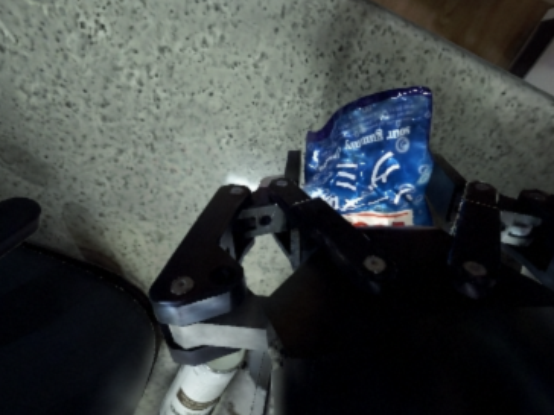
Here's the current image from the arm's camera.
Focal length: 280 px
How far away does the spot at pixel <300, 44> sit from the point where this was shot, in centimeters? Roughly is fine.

~19cm

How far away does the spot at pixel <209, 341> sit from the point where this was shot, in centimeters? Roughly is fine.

~8cm

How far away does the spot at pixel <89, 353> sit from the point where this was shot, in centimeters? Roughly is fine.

~26cm

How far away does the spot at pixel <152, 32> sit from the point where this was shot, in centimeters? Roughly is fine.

~20cm

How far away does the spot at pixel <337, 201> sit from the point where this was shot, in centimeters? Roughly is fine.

~16cm

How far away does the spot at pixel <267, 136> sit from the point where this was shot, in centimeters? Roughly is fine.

~23cm

